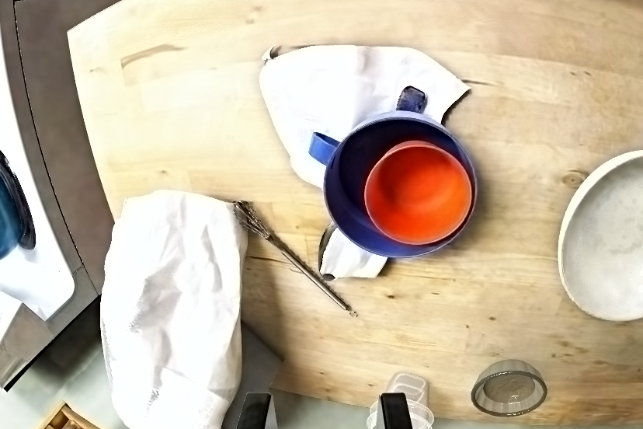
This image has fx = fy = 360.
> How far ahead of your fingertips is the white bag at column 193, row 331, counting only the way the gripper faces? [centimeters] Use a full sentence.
In the pointing direction, the distance still to close between the jaws and the white bag at column 193, row 331 is 20.6cm.
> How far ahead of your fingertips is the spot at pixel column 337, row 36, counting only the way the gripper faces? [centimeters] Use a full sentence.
In the pointing direction, the distance still to close between the jaws and the spot at pixel column 337, row 36 is 20.9cm.
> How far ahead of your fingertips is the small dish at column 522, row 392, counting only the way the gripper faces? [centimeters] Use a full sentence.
In the pointing direction, the distance still to close between the jaws and the small dish at column 522, row 392 is 20.3cm.
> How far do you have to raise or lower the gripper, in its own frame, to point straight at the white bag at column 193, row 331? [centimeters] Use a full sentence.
In the tool frame, the vertical correction needed to align with the white bag at column 193, row 331 is 11.3cm down.
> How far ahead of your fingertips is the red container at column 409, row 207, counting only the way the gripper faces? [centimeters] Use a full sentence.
In the pointing direction, the distance still to close between the jaws and the red container at column 409, row 207 is 20.4cm.
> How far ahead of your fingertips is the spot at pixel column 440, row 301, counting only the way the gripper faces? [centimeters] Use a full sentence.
In the pointing direction, the distance still to close between the jaws and the spot at pixel column 440, row 301 is 22.6cm.
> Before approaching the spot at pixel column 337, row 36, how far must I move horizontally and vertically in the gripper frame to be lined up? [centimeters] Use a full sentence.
To center the spot at pixel column 337, row 36 on the tool axis, the gripper moves 0.3cm to the right and 14.6cm up.
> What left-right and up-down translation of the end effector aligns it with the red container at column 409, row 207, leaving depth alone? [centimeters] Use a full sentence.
Aligning the claw with the red container at column 409, row 207 in the gripper's own frame takes 6.1cm to the right and 1.1cm up.
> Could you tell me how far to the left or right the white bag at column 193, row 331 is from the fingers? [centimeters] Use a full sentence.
Taken left-right from the claw, the white bag at column 193, row 331 is located 14.0cm to the left.
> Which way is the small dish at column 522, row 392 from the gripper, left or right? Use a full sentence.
To reach the small dish at column 522, row 392, the hand has to go right.
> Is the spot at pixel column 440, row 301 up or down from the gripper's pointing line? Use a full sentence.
For pointing at the spot at pixel column 440, row 301, the required vertical shift in gripper coordinates is down.
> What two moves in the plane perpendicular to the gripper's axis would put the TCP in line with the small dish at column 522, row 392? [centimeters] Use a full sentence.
To center the small dish at column 522, row 392 on the tool axis, the gripper moves 22.1cm to the right and 20.5cm down.
